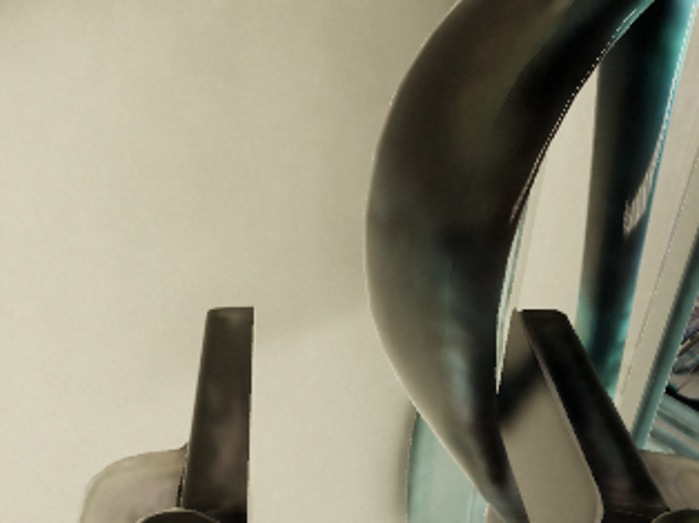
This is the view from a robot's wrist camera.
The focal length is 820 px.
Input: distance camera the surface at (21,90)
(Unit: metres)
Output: ~0.176 m
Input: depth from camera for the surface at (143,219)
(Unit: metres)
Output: ~0.217 m
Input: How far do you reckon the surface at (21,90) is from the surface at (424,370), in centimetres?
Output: ~11.1 cm
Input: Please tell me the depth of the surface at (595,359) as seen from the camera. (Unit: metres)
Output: ~0.122 m
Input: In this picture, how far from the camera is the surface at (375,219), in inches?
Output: ~4.8 in
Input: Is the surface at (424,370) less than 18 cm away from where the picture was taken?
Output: yes
